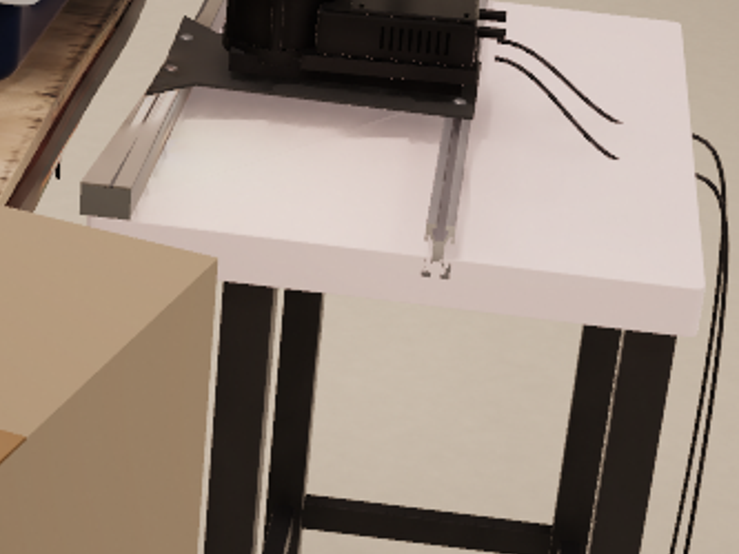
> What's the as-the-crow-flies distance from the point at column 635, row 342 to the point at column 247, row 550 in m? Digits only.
0.33
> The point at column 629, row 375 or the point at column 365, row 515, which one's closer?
point at column 629, row 375
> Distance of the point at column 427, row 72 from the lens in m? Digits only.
1.76
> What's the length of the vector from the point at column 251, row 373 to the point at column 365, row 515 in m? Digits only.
0.66
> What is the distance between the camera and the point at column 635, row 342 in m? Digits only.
1.60
